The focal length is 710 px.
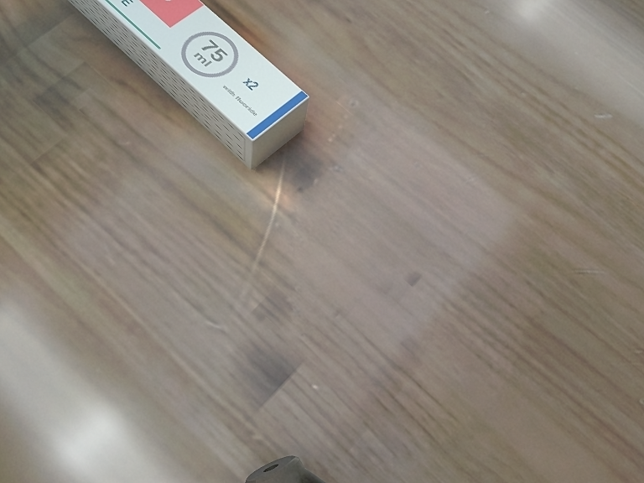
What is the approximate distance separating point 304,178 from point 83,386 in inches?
5.32

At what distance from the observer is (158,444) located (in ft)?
0.94

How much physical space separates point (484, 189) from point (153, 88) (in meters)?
0.17

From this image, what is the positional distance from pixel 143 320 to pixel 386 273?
109 mm

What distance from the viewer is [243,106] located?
31.4 centimetres

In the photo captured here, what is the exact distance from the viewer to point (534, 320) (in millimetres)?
323

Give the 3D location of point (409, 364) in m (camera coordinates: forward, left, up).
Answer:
(0.309, -0.038, -0.054)

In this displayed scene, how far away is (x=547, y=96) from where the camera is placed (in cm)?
36.8

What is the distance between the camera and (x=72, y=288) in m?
0.31

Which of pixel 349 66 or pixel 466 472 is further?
pixel 349 66

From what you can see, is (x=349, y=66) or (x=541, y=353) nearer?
(x=541, y=353)

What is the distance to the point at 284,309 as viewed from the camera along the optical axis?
31.3 cm

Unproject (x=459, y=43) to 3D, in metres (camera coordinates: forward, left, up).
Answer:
(0.375, -0.073, 0.105)

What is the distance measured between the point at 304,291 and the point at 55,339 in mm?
108

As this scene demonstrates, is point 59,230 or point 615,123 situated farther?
point 615,123

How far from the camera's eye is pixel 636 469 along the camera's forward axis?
30.3cm

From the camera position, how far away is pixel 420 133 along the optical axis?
13.88 inches
